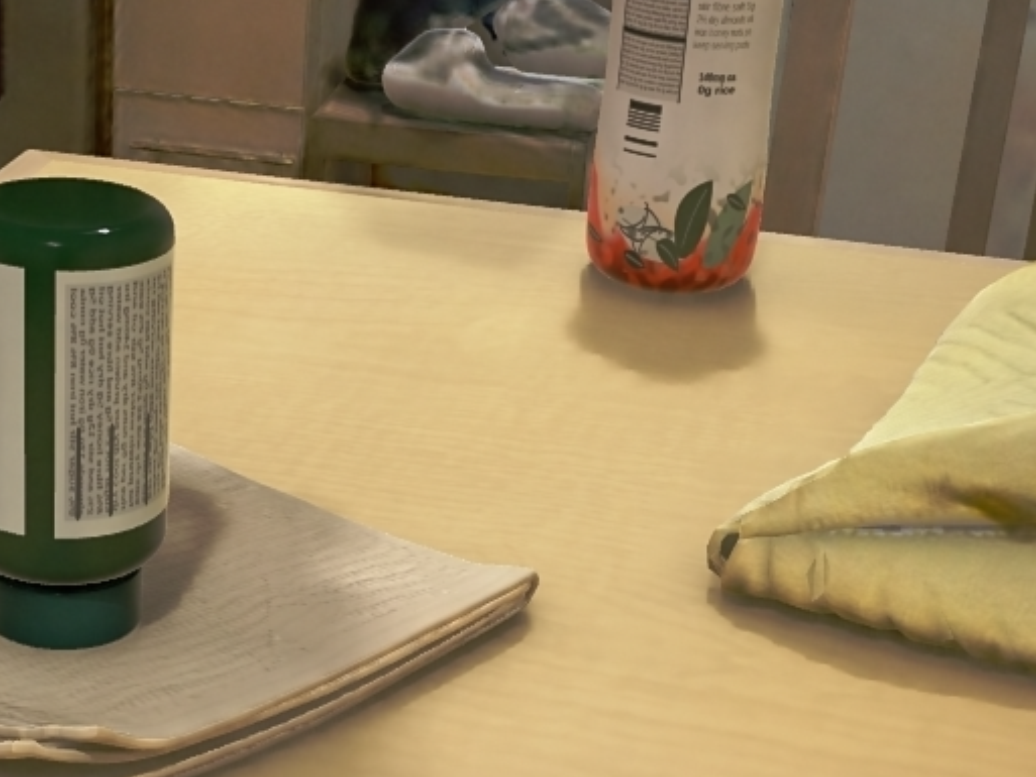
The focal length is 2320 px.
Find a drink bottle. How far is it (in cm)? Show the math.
Position in the image: (711, 67)
Endpoints: (602, 96), (769, 115)
Apparent size = sqrt((769 - 602)**2 + (115 - 96)**2) = 168 px
Actual size ~ 6.0 cm
Distance = focal length * actual size / apparent size = 2320 * 6.0 / 168 = 82.9 cm
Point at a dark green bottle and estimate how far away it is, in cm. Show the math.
Position in the image: (101, 342)
Endpoints: (64, 177), (64, 588)
Apparent size = 588 - 177 = 411 px
Actual size ~ 9.5 cm
Distance = focal length * actual size / apparent size = 2320 * 9.5 / 411 = 53.6 cm
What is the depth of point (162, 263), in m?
0.522
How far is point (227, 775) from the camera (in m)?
0.534
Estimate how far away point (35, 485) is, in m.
0.529
